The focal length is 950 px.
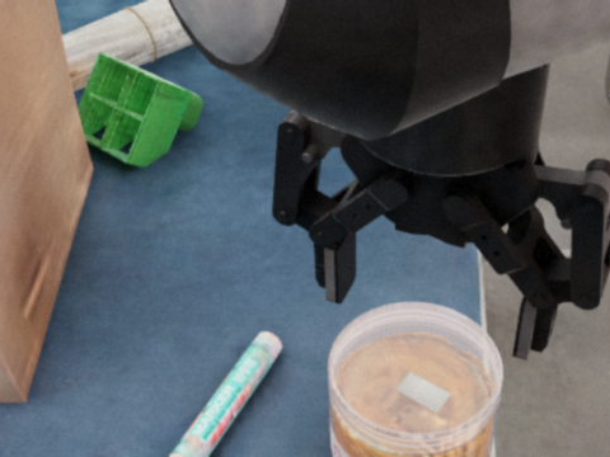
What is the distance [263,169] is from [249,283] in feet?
0.369

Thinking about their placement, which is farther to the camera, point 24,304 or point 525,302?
point 24,304

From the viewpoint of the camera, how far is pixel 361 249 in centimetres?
60.4

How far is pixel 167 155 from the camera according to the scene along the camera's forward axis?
27.01 inches

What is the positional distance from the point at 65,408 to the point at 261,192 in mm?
204

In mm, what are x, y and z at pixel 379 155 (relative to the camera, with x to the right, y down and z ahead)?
(28, -27, 350)

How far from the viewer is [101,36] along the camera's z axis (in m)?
0.741

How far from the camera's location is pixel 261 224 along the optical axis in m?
0.627

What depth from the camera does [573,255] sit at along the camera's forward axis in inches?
14.57

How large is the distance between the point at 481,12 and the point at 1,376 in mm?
413

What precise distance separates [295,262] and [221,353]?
8.4 cm

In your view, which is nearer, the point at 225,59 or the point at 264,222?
the point at 225,59

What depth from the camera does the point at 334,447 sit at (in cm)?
46.8

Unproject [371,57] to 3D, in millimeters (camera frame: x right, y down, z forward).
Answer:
(11, -29, 158)

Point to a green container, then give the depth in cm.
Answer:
[135,89], 68.1 cm

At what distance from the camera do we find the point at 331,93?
17.1 centimetres

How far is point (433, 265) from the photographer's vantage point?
590 millimetres

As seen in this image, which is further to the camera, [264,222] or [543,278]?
[264,222]
